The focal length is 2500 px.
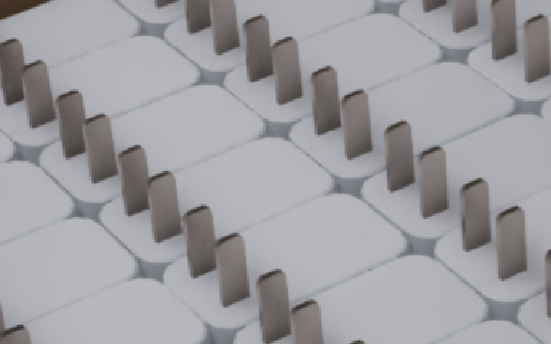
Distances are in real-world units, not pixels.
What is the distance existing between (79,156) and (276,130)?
0.046 meters

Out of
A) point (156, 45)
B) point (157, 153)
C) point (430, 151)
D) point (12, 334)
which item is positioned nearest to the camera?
point (12, 334)

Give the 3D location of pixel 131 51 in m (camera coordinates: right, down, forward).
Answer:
(-0.035, -0.029, 0.603)

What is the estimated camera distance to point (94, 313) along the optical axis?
518 mm

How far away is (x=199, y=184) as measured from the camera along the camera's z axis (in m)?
0.554

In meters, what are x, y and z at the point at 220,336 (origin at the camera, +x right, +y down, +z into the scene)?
(-0.011, 0.034, 0.513)

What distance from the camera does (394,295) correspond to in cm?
51.4

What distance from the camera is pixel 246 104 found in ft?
1.904

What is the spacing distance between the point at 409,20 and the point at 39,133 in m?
0.095

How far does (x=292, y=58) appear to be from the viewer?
573 mm

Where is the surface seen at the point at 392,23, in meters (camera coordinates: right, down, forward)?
(0.028, -0.036, 0.603)

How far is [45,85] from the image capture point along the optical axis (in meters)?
0.575

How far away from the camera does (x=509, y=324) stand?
1.651 ft

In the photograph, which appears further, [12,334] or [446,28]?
[446,28]

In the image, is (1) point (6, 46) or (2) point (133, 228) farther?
(1) point (6, 46)

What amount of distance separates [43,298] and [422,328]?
8.1 cm

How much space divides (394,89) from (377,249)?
2.45 inches

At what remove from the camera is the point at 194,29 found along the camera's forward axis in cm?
60.7

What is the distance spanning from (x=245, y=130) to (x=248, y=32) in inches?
0.96

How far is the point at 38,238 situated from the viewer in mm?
542

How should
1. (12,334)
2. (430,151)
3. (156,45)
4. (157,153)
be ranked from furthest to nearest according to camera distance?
1. (156,45)
2. (157,153)
3. (430,151)
4. (12,334)

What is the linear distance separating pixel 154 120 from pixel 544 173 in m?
0.093

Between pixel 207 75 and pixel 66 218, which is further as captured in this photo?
pixel 207 75
